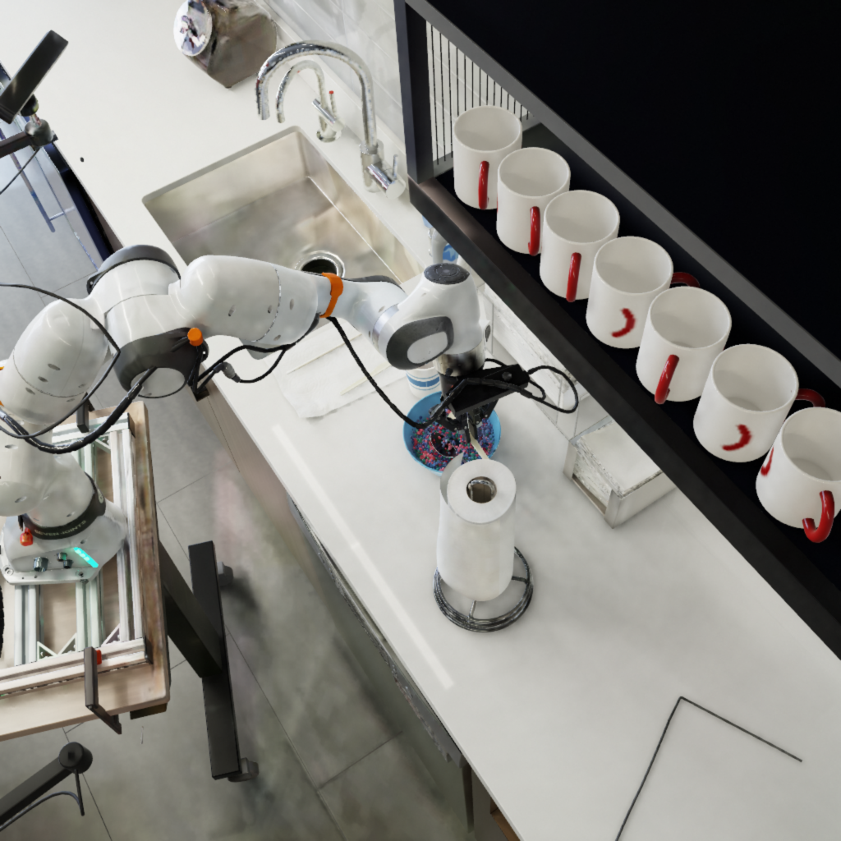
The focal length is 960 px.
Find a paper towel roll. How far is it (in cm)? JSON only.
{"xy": [480, 521], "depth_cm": 132.3}
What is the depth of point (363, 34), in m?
1.953
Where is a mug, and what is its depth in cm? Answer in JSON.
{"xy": [761, 406], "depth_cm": 99.9}
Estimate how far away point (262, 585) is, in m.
2.573
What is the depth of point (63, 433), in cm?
185.8
